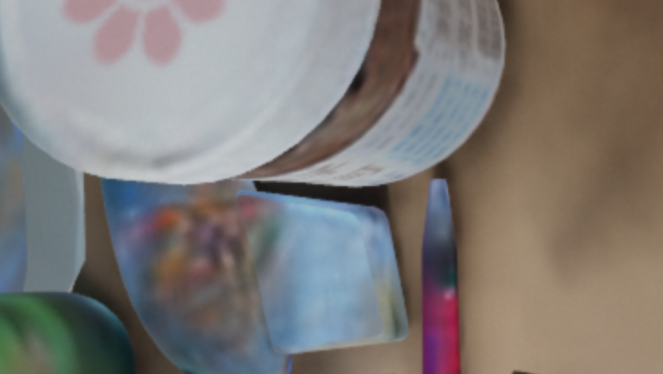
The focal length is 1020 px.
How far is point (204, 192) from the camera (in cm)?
28.4
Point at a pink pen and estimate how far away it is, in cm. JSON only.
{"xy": [439, 276], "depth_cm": 26.3}
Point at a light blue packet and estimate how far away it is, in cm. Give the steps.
Pixel: (341, 249)
Edge pixels: (309, 198), (339, 348)
Span in the image = √((339 − 309)² + (348 − 198)²) = 153 px
Actual span ≈ 4.0 cm
Depth = focal length × actual span ÷ span in the image = 1020 × 4.0 ÷ 153 = 26.7 cm
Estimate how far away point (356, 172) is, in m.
0.24
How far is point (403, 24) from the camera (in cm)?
20.9
